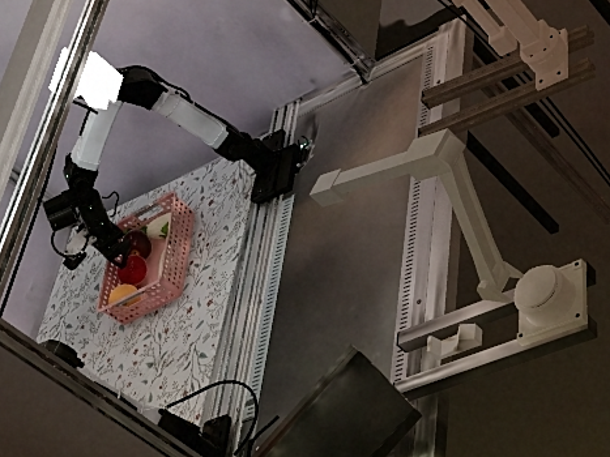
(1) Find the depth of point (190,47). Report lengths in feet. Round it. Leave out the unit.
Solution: 11
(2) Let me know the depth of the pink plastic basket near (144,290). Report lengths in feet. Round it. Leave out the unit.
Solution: 10
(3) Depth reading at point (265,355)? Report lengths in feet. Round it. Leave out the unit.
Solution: 9
